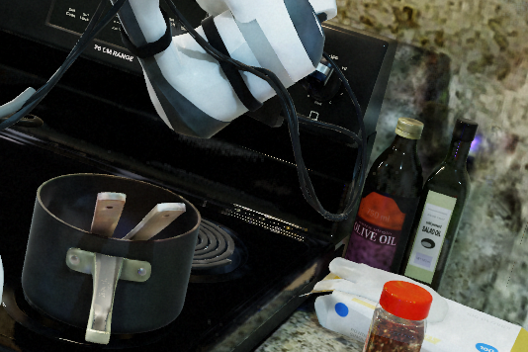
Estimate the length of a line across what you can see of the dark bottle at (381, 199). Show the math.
Actual size: about 7.6 cm
Edge pixels: (361, 194), (416, 209)
Size in pixels = sqrt((416 - 361)^2 + (209 - 194)^2) = 57 px
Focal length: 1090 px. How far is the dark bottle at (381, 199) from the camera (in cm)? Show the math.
Depth = focal length * actual size / size in pixels = 1090 * 7.6 / 57 = 145.3 cm
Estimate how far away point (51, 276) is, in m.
1.093
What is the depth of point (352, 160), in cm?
153.4
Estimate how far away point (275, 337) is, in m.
1.347
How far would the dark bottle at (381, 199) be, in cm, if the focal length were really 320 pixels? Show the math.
Depth = focal length * actual size / size in pixels = 320 * 7.6 / 57 = 42.7 cm
